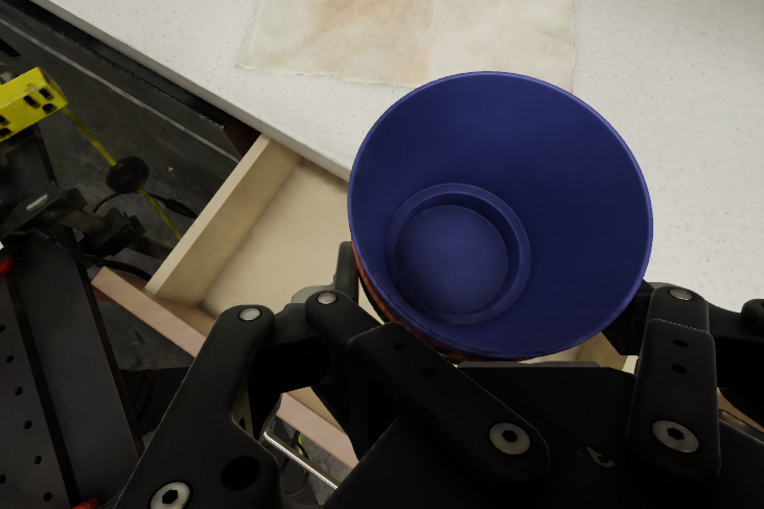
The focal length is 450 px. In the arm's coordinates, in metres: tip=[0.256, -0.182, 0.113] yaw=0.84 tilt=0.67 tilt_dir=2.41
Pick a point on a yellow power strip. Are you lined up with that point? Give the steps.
Yellow power strip: at (14, 111)
Where the gripper would land, going straight down: (451, 262)
Error right in the image ≈ -0.328 m
Error up in the image ≈ 0.158 m
Image right, in the arm's axes = (cos(yaw), sin(yaw)) = (cos(0.84), sin(0.84)) = (0.667, 0.745)
Image up, in the arm's axes = (-sin(yaw), cos(yaw)) = (-0.745, 0.667)
Move = error right × image right + error up × image up = -0.328 × (0.667, 0.745) + 0.158 × (-0.745, 0.667) = (-0.336, -0.139) m
Goal = tip + move = (0.256, -0.182) + (-0.336, -0.139) = (-0.080, -0.321) m
Distance to move = √((-0.336)² + (-0.139)²) = 0.364 m
Lined up (within 0.02 m)? 0.364 ≥ 0.02, so no
